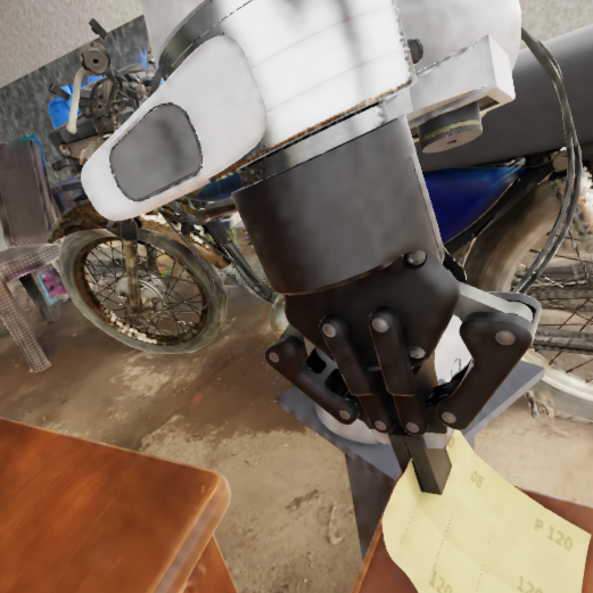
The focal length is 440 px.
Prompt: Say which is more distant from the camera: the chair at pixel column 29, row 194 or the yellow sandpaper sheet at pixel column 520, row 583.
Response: the chair

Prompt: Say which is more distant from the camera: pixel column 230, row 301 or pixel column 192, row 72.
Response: pixel column 230, row 301

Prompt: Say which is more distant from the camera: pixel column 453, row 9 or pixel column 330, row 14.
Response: pixel column 453, row 9

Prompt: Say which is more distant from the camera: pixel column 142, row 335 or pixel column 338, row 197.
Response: pixel column 142, row 335

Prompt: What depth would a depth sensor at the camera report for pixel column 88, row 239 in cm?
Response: roughly 123.4 centimetres

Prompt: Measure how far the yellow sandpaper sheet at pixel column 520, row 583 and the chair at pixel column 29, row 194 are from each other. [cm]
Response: roughly 204.3 centimetres

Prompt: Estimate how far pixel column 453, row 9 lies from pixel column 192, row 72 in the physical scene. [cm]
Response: roughly 19.8 centimetres

